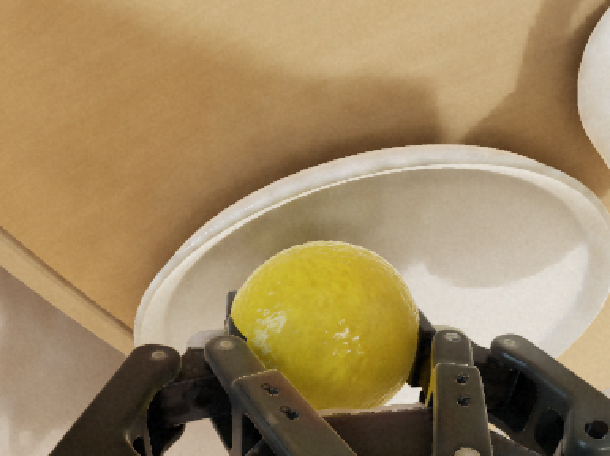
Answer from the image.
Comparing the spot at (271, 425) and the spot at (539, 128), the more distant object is the spot at (539, 128).
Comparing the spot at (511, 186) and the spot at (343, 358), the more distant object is the spot at (511, 186).
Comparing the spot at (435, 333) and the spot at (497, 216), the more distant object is the spot at (497, 216).
